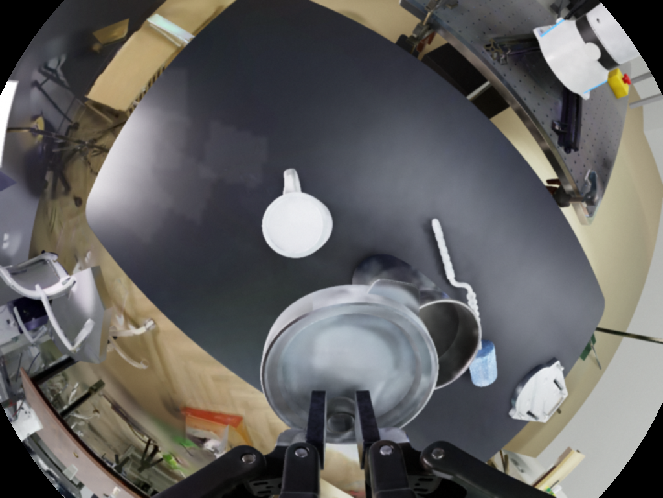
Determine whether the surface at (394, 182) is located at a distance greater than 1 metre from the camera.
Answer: No
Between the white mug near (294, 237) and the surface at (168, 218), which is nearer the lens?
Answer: The white mug near (294, 237)
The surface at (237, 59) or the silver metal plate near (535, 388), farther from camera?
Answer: The silver metal plate near (535, 388)
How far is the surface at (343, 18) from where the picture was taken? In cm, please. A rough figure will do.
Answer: Roughly 35 centimetres
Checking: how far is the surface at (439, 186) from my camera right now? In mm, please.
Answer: Roughly 386 millimetres
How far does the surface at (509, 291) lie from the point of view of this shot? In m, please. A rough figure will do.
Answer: Roughly 0.41 metres
